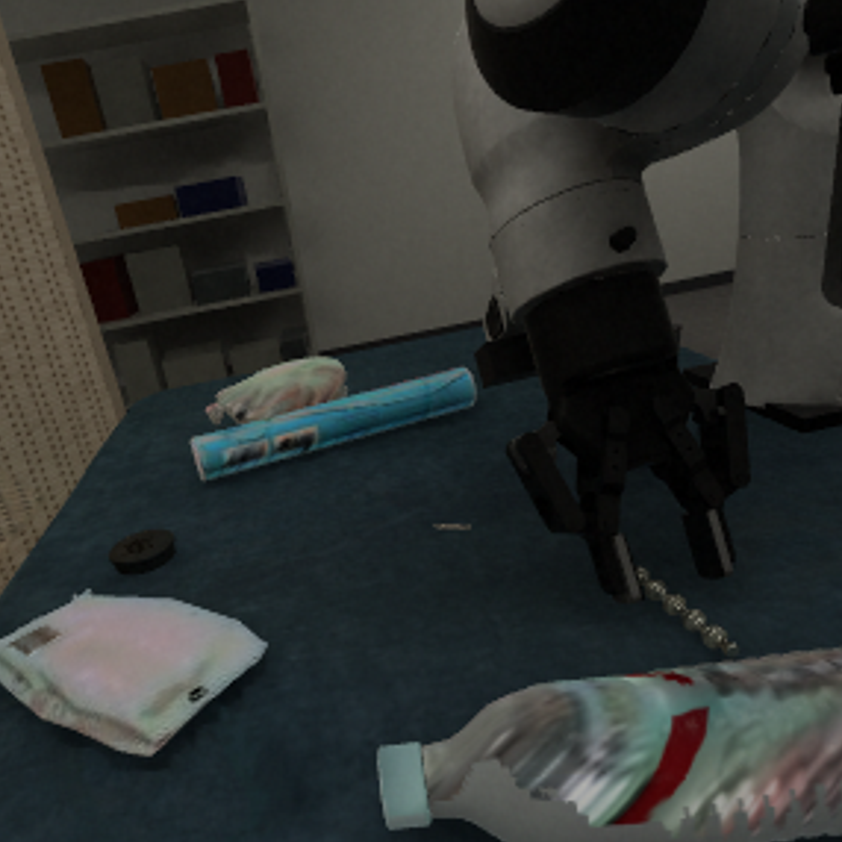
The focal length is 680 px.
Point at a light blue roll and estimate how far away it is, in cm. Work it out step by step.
Location: (216, 454)
Edges: (194, 460), (476, 385)
Span in the image = √((476 − 194)² + (460 − 385)²) = 292 px
Physical span ≈ 30.5 cm
Distance from the camera = focal length × physical span ÷ span in the image = 680 × 30.5 ÷ 292 = 71.0 cm
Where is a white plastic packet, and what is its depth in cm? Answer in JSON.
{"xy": [86, 643], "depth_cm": 40.1}
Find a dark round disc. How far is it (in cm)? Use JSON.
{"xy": [157, 549], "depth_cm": 53.2}
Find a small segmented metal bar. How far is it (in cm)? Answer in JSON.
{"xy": [693, 622], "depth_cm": 35.9}
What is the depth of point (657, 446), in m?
0.372
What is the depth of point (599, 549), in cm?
36.8
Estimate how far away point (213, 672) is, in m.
0.375
